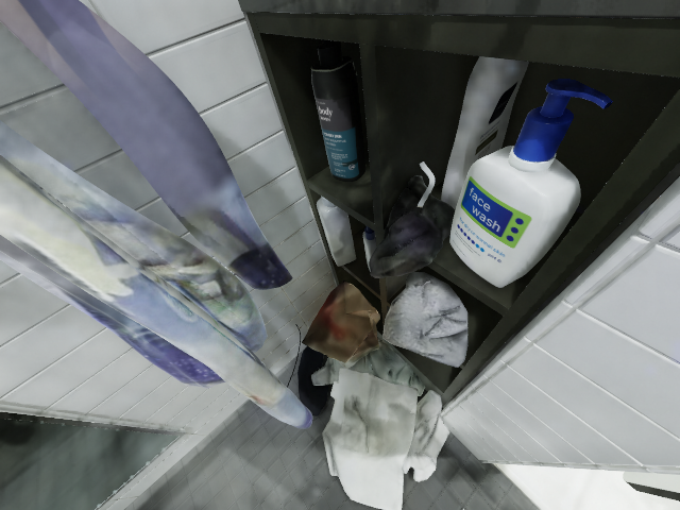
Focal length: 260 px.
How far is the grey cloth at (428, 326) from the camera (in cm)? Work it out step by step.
Actual span: about 14.8 cm
Edge pixels: (418, 354), (446, 283)
Span in pixels = sqrt((446 - 418)^2 + (354 - 283)^2) = 76 px
Distance = focal length * actual span / span in pixels = 260 * 14.8 / 76 = 50.6 cm
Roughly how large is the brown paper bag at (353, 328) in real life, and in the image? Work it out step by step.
Actual span: about 20.3 cm
Edge pixels: (319, 309), (379, 343)
Span in pixels = sqrt((379 - 319)^2 + (343 - 309)^2) = 69 px
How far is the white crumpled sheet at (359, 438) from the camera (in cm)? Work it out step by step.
Actual span: about 24.7 cm
Edge pixels: (321, 432), (410, 447)
Span in pixels = sqrt((410 - 321)^2 + (447 - 432)^2) = 90 px
Distance = focal length * actual span / span in pixels = 260 * 24.7 / 90 = 71.4 cm
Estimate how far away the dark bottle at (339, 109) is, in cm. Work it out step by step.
Actual span: about 6.4 cm
Edge pixels: (318, 112), (360, 108)
Span in pixels = sqrt((360 - 318)^2 + (112 - 108)^2) = 42 px
Distance = focal length * actual span / span in pixels = 260 * 6.4 / 42 = 39.6 cm
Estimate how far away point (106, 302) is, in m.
0.247
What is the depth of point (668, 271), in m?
0.134
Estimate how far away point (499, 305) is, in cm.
30.1
